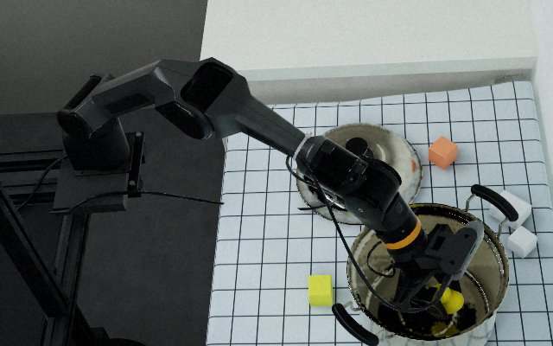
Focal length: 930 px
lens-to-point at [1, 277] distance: 1.48 meters
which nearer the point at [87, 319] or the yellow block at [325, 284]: The yellow block at [325, 284]
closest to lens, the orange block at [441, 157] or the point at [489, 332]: The point at [489, 332]
